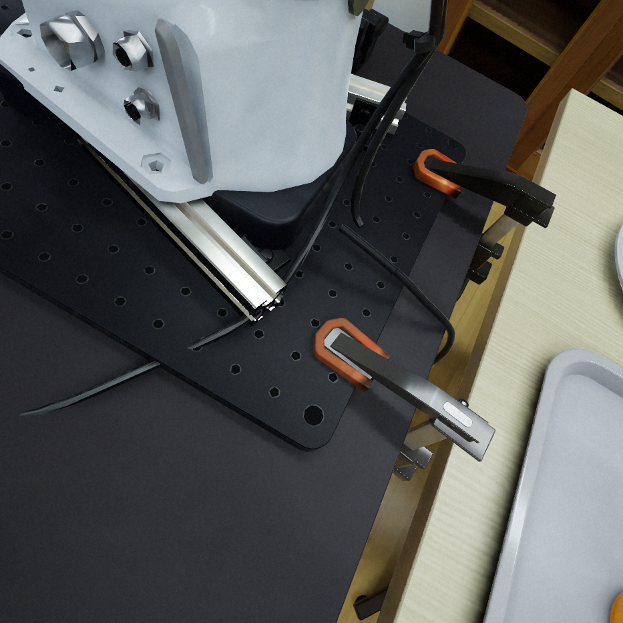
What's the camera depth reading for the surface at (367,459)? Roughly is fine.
about 24 centimeters
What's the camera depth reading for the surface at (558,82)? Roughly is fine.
about 117 centimeters
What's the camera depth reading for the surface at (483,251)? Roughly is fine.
about 37 centimeters
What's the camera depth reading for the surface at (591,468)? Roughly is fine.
about 34 centimeters
